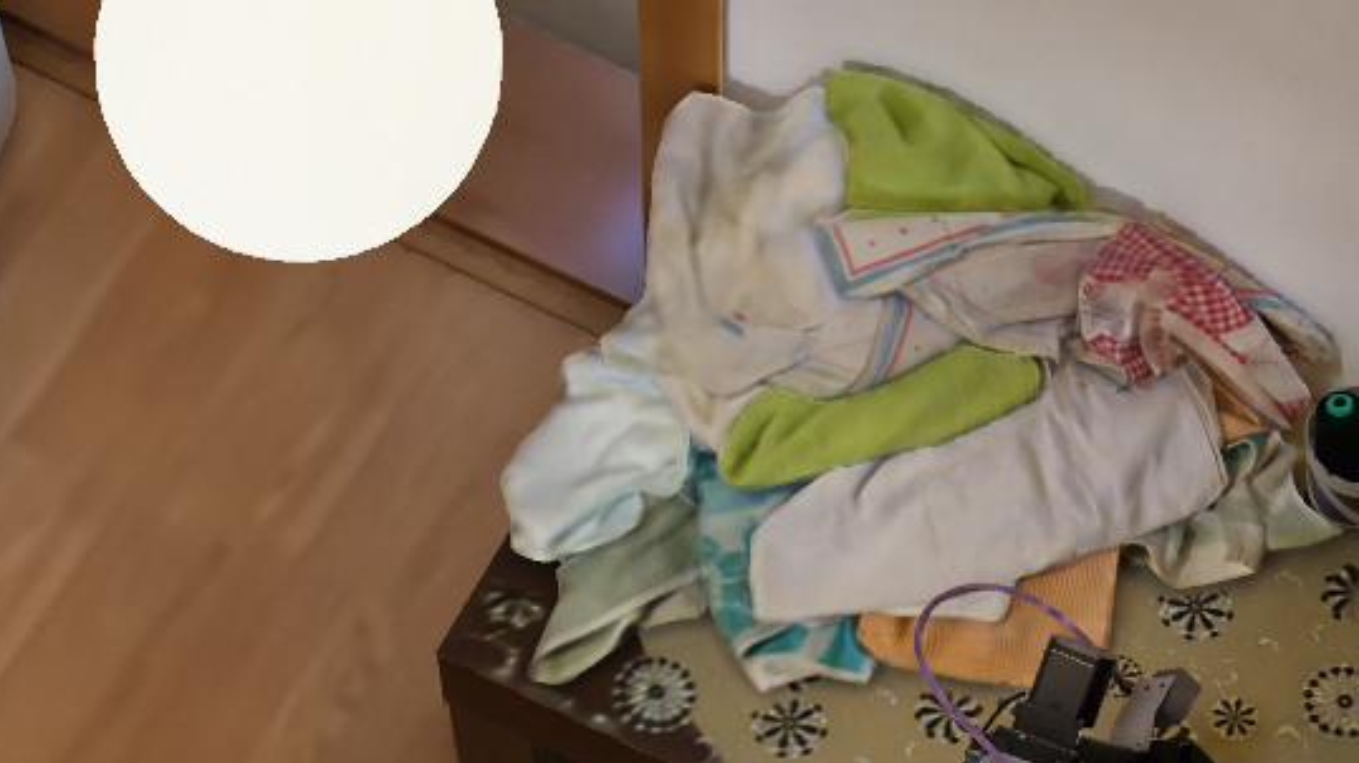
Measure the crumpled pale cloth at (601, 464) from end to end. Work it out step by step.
True size: about 18.0 cm
Endpoints: (548, 560), (651, 376)
Size in pixels = sqrt((651 - 548)^2 + (560 - 376)^2) = 211 px
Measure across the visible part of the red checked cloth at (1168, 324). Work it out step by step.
True size: about 22.0 cm
Endpoints: (1081, 276), (1308, 402)
Size in pixels = sqrt((1308 - 1081)^2 + (402 - 276)^2) = 260 px
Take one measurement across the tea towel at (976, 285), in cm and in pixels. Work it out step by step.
True size: about 10.9 cm
Endpoints: (976, 212), (977, 343)
Size in pixels = sqrt((977 - 976)^2 + (343 - 212)^2) = 131 px
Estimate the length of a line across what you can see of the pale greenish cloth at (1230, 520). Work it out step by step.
True size: about 14.4 cm
Endpoints: (1151, 570), (1292, 483)
Size in pixels = sqrt((1292 - 1151)^2 + (570 - 483)^2) = 166 px
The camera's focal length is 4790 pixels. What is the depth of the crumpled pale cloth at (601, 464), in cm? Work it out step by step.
Depth = focal length * true size / size in pixels = 4790 * 18.0 / 211 = 408.6 cm
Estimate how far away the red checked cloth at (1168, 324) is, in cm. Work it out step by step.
Depth = focal length * true size / size in pixels = 4790 * 22.0 / 260 = 405.3 cm
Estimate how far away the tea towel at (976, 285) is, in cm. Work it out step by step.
Depth = focal length * true size / size in pixels = 4790 * 10.9 / 131 = 398.6 cm
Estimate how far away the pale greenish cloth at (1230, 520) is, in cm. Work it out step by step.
Depth = focal length * true size / size in pixels = 4790 * 14.4 / 166 = 415.5 cm
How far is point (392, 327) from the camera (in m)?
4.718
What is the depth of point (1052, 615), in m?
3.849
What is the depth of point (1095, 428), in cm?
402.7
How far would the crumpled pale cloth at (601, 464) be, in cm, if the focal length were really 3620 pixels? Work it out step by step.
Depth = focal length * true size / size in pixels = 3620 * 18.0 / 211 = 308.8 cm
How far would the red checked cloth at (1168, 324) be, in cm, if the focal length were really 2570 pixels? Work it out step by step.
Depth = focal length * true size / size in pixels = 2570 * 22.0 / 260 = 217.5 cm
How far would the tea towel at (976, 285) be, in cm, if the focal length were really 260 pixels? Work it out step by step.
Depth = focal length * true size / size in pixels = 260 * 10.9 / 131 = 21.6 cm
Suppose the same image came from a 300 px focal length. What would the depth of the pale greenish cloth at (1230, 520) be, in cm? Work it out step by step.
Depth = focal length * true size / size in pixels = 300 * 14.4 / 166 = 26.0 cm
